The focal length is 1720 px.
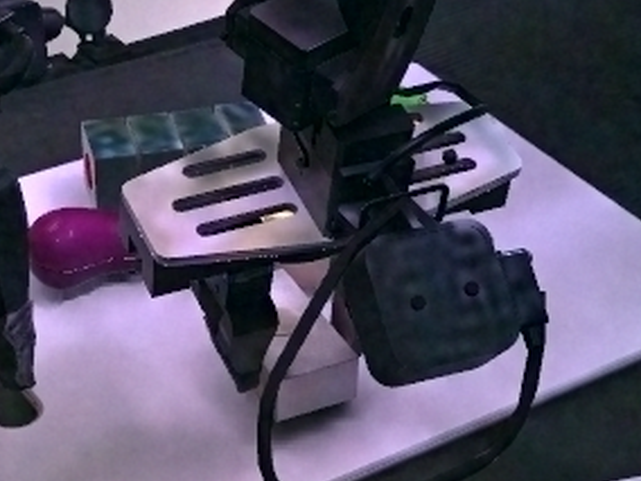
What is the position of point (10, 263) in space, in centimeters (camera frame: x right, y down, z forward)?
(-10.9, 0.8, 60.1)

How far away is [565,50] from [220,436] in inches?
16.01

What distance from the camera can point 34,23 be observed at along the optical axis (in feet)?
3.135

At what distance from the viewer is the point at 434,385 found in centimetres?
74.8

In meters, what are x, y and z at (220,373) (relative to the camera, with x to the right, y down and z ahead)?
(-0.044, 0.058, 0.749)

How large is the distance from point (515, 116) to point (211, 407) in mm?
307

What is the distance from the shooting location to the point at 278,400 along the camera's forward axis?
2.302 ft

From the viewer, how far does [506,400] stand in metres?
0.740

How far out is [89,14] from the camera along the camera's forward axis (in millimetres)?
994

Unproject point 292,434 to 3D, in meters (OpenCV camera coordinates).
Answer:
(-0.012, 0.081, 0.717)

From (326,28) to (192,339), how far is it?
9.10 inches

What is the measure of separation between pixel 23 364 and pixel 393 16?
18.2 cm

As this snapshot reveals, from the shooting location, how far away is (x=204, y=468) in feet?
2.289

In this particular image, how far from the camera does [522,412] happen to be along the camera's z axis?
1.914ft

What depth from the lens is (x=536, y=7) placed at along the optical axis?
1066mm

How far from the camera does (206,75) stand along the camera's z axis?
0.985 metres
